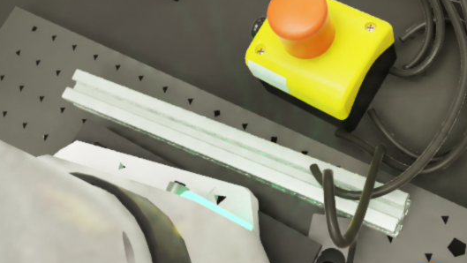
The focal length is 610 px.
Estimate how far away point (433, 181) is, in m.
0.403
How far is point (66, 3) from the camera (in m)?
0.561
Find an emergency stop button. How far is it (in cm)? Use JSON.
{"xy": [306, 37], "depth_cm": 36.7}
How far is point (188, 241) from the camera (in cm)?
29.7
